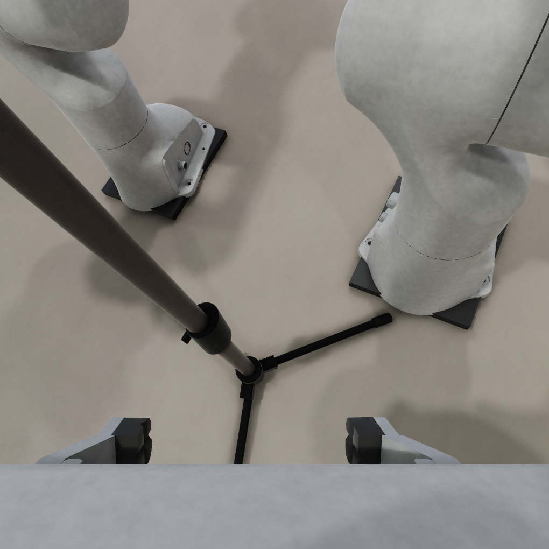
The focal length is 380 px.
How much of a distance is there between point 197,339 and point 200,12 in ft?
2.98

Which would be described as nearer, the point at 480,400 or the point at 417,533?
the point at 417,533

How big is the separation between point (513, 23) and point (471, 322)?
15.13 inches

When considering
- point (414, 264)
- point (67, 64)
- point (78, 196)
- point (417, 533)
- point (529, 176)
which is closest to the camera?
point (417, 533)

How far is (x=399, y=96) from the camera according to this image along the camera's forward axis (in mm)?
277

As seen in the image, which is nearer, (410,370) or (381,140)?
(410,370)

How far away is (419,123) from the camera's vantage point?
28.9 cm

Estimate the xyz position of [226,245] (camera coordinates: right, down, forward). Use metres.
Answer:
(-0.084, -0.048, 0.653)

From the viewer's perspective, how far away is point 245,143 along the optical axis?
2.430ft

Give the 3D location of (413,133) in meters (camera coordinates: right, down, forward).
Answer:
(0.102, -0.104, 0.299)

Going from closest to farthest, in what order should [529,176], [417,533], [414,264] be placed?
[417,533], [529,176], [414,264]

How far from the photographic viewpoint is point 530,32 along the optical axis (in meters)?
0.23

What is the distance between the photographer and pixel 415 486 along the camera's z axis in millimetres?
91

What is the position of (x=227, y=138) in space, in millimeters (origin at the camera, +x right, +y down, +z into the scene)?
(-93, -261, 753)

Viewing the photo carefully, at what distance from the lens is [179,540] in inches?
2.81

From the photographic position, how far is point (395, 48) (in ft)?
0.85

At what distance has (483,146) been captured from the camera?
1.150ft

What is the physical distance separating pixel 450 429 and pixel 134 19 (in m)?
1.10

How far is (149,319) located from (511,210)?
0.51 metres

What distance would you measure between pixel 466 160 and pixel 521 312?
1.006ft

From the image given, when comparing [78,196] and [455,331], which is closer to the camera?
[78,196]

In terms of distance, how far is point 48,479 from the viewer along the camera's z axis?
8.7 centimetres

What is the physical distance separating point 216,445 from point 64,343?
0.32 metres
